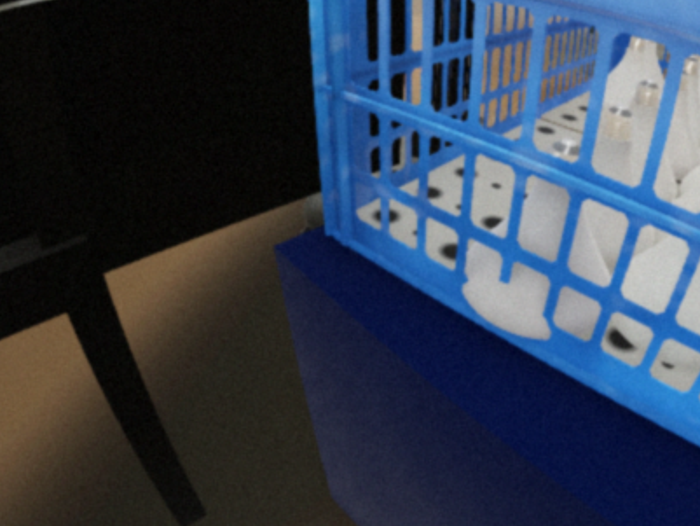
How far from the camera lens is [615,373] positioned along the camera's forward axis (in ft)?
1.00

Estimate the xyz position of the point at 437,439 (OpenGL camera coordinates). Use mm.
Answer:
(62, -131, -368)

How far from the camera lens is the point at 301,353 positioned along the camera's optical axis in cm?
53.0

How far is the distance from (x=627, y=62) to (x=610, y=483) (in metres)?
0.67

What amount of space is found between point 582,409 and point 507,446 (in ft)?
0.20

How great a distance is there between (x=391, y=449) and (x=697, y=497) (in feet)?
0.87

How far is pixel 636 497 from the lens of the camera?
256mm

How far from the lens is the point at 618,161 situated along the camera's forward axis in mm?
386

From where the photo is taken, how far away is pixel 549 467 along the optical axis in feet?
0.92

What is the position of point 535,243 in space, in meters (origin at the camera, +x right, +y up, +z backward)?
(0.123, 0.012, -0.333)

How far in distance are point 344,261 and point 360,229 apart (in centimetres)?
3.1

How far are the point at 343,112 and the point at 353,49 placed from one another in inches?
2.40

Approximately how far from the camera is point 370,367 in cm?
40.4

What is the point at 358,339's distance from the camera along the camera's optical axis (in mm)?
400

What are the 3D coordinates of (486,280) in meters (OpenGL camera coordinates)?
(0.094, -0.013, -0.355)

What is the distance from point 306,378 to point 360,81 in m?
0.31

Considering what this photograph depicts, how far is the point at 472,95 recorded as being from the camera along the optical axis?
11.63 inches

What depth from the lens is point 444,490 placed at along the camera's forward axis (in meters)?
0.40
